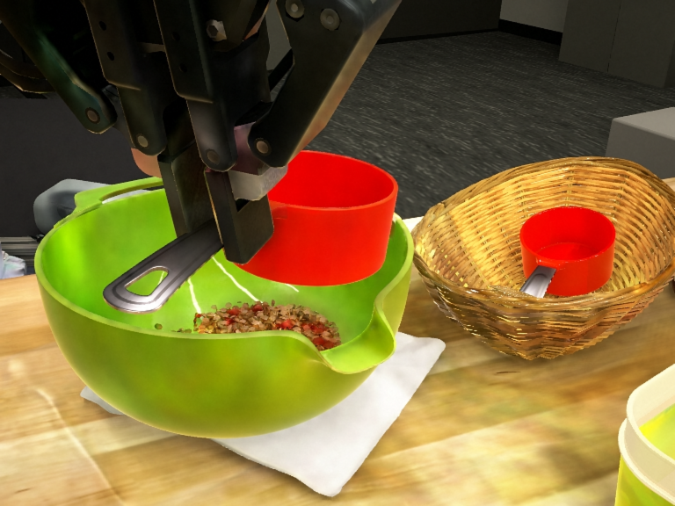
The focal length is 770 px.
The extra depth of point [199, 314] over point [177, 82] is 25 centimetres.
Point [177, 82] lies at a distance from the small red measuring cup at [577, 266] of about 35 centimetres.
Subtracting the depth of point [75, 24] from that of point [25, 271] gives 62 centimetres.
Straight-line distance, point [379, 404] to point [75, 24]: 25 centimetres.
The small red measuring cup at [577, 266] lies at roughly 50 centimetres from the camera.
The estimated depth of point [292, 457] from the camera is 38 centimetres.
The distance of point [199, 314] from point [25, 271] is about 49 centimetres.
Seen from the camera, point [472, 198] lies at a depth of 55 centimetres.
